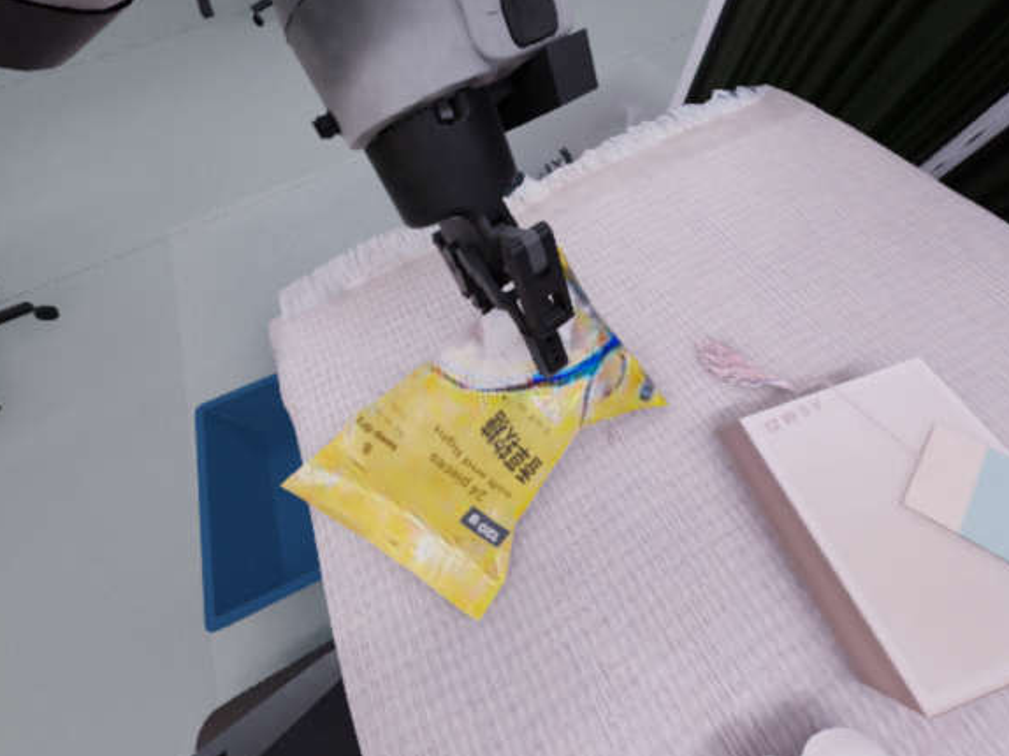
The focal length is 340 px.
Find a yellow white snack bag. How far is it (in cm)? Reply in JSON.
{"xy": [487, 436], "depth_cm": 24.2}
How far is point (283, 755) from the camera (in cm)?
25.2
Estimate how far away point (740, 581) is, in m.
0.24
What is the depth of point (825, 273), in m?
0.34
